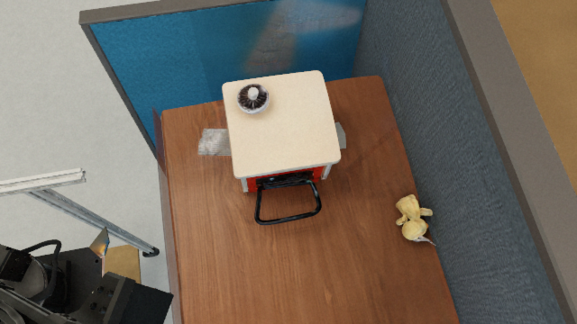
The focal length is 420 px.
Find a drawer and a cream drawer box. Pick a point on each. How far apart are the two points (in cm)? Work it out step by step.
Drawer: pixel (306, 173), depth ~ 62.2 cm
Cream drawer box: pixel (271, 134), depth ~ 59.5 cm
Difference in the image plane ~ 7.5 cm
Depth difference = 62.2 - 59.5 = 2.7 cm
Straight-line distance = sqrt(difference in the image plane**2 + depth difference**2) = sqrt(7.5**2 + 2.7**2) = 8.0 cm
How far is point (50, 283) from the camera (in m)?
0.490
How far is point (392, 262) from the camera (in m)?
0.640
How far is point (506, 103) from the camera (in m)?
0.444
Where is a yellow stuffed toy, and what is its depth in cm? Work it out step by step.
Location: (416, 223)
Edges: (411, 194), (416, 241)
Span in the image = sqrt((416 - 411)**2 + (241 - 194)**2) = 47 px
Real span ~ 7.3 cm
Depth = focal length * real span / span in the image = 420 * 7.3 / 47 = 65.2 cm
